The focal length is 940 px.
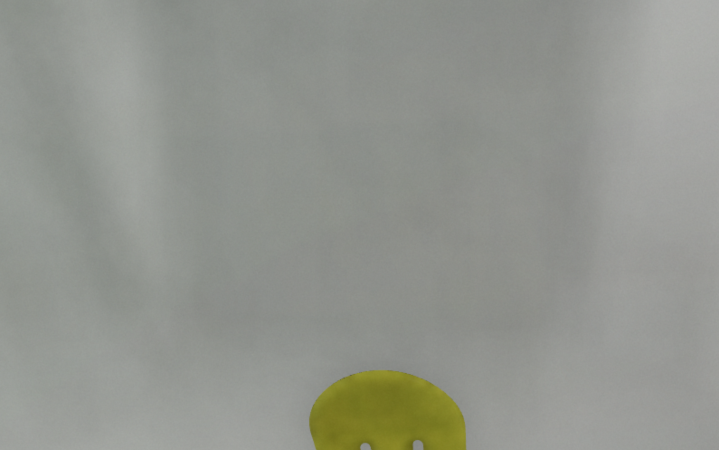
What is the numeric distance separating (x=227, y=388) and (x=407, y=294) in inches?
1.23

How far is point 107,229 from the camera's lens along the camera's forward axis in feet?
0.42

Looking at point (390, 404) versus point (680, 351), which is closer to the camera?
point (390, 404)

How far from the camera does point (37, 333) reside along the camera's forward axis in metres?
0.14

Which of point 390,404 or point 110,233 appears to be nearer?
point 390,404

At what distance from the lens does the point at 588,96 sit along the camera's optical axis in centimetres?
11.5

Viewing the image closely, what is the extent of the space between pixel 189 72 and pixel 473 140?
37 millimetres

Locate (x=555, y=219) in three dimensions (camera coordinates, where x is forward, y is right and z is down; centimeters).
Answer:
(12.2, 2.6, -0.1)

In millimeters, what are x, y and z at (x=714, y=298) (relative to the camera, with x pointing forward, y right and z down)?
(124, 47, 10)

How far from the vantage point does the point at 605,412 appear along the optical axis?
0.13 metres

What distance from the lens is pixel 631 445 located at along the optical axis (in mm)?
134

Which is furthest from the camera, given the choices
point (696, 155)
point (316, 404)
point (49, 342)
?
point (49, 342)

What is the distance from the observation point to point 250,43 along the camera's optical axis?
0.383 ft

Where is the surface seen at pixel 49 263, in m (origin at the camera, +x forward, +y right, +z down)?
(0.133, -0.044, 0.005)

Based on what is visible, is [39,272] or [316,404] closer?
[316,404]

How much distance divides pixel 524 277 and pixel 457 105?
26 millimetres

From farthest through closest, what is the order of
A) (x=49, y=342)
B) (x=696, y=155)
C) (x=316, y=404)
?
(x=49, y=342) > (x=696, y=155) > (x=316, y=404)

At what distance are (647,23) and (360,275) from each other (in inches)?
1.93

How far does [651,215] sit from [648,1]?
0.089 ft

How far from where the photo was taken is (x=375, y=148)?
0.395ft

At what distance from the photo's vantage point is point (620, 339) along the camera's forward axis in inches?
5.03

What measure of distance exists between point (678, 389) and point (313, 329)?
52mm

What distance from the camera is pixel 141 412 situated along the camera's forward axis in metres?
0.14
